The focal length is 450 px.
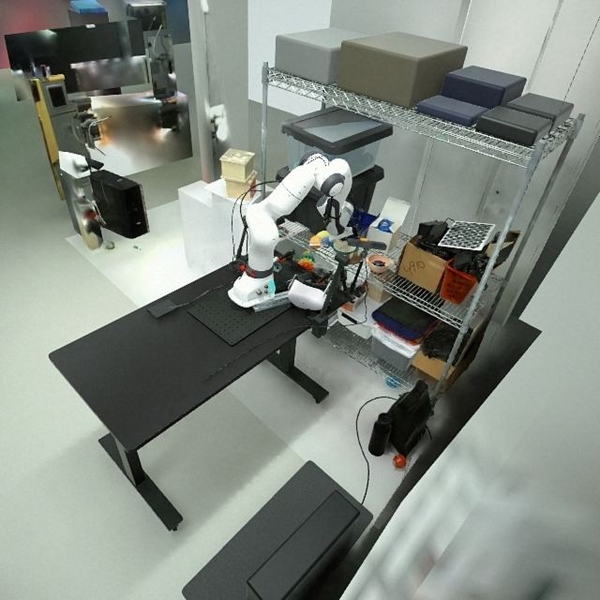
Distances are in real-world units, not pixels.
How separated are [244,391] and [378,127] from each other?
1.676 m

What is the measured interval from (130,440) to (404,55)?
1.754 meters

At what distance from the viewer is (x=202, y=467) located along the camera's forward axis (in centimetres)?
227.5

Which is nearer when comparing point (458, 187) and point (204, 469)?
point (204, 469)

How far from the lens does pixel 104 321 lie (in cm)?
302.4

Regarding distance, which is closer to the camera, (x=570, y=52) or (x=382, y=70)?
(x=382, y=70)

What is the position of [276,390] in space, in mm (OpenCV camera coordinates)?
(-143, 540, 2680)

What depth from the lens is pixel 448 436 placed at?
99.18 inches

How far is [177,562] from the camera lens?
6.350ft

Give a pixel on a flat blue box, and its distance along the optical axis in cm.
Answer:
(441, 105), 179.3 cm

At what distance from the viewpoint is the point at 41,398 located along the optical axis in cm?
251.8

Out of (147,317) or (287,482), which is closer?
(147,317)

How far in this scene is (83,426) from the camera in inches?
94.73

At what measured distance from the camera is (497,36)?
8.036 feet

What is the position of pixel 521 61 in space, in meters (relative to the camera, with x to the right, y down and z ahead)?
(1.202, -1.293, 2.435)

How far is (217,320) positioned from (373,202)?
195.8 centimetres

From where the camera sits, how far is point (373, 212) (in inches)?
138.56

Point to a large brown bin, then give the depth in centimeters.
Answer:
[405, 83], 180.6 centimeters

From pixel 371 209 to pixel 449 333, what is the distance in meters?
1.339
